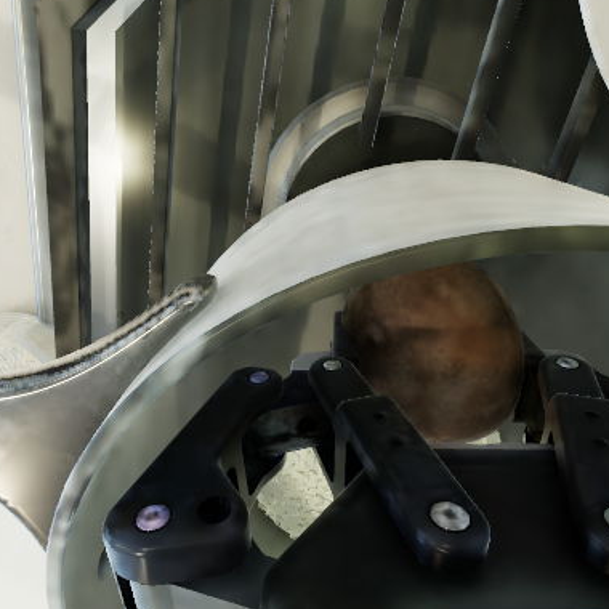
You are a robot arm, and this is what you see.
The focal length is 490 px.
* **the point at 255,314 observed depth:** 7.5 centimeters
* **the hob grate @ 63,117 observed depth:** 17.2 centimeters
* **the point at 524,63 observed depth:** 20.2 centimeters
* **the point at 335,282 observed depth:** 7.3 centimeters
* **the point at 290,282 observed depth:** 7.6 centimeters
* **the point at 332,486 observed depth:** 11.6 centimeters
